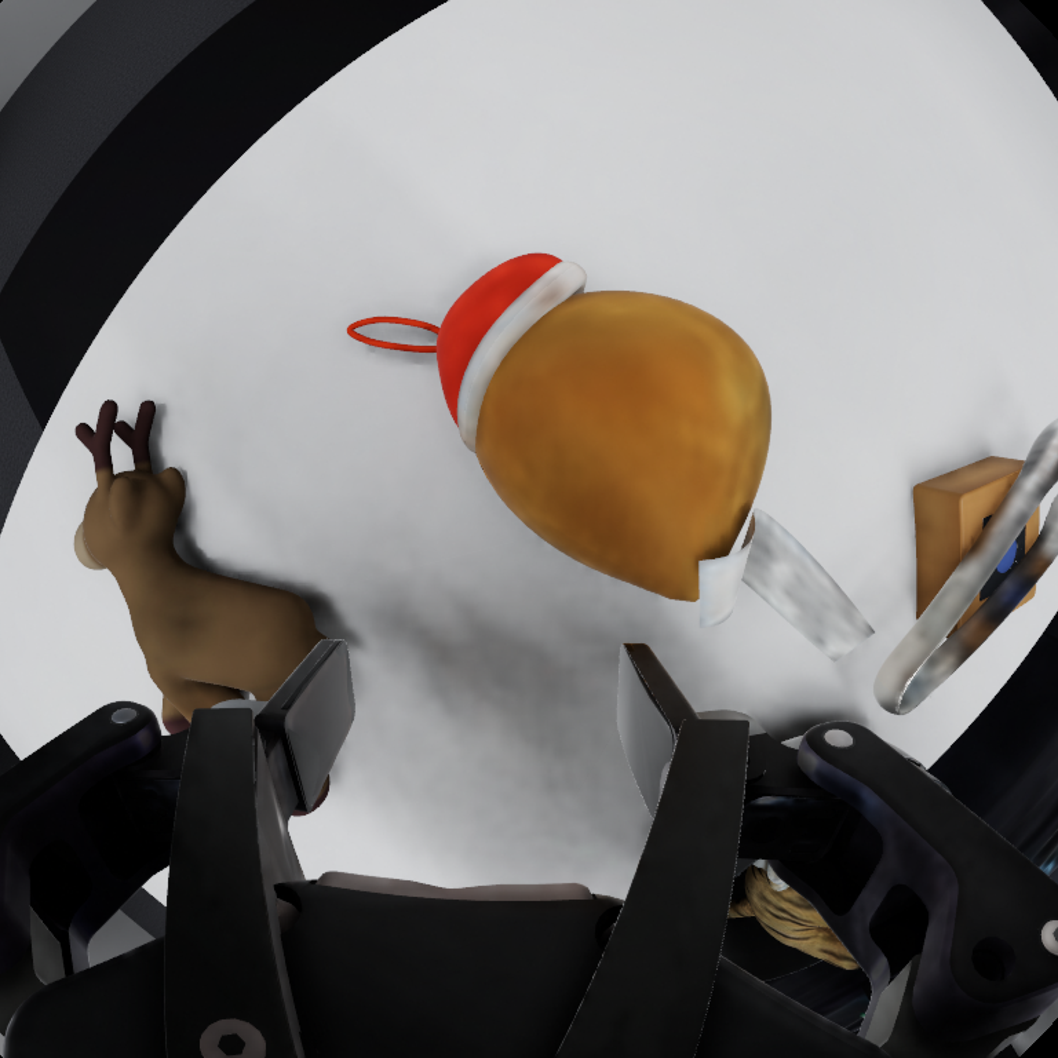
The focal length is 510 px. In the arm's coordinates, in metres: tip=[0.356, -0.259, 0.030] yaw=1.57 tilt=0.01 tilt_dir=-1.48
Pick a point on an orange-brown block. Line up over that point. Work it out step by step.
Orange-brown block: at (953, 502)
Spot straight below the gripper: (498, 554)
Offset right in the image ≈ 0.234 m
Offset up in the image ≈ 0.034 m
Image right, in the arm's axes = (cos(yaw), sin(yaw)) = (cos(1.57), sin(1.57)) = (0.001, 1.000)
Image up, in the arm's axes = (-sin(yaw), cos(yaw)) = (-1.000, 0.001)
Move = offset right * image right + offset up * image up = 0.234 * (0.001, 1.000) + 0.034 * (-1.000, 0.001) = (-0.034, 0.234) m
Goal = tip + move = (0.356, -0.259) + (-0.034, 0.234) = (0.322, -0.025) m
Length of the move = sqrt((-0.034)^2 + 0.234^2) = 0.236 m
Already lined up (within 0.02 m)? 0.236 >= 0.02, so no
